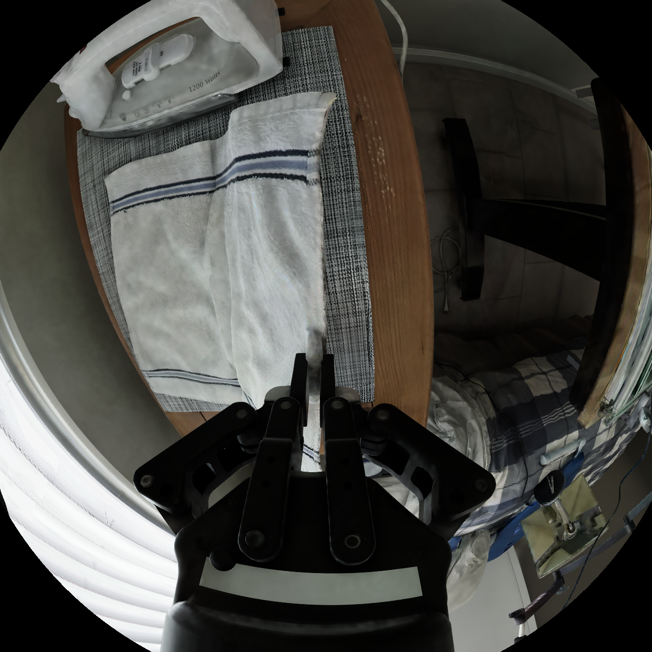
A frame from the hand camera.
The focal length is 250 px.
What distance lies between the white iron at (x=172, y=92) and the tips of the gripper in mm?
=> approximately 253 mm
